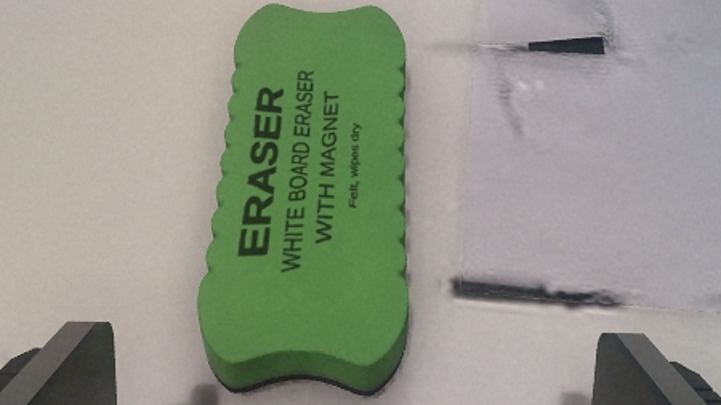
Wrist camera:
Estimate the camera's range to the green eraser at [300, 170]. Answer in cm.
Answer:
23.3 centimeters
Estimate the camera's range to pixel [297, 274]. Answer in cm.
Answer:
21.4 centimeters
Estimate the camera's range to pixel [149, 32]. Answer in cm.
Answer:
28.6 centimeters
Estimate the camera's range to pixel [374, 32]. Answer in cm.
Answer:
26.1 centimeters
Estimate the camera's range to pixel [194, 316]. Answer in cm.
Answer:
22.6 centimeters
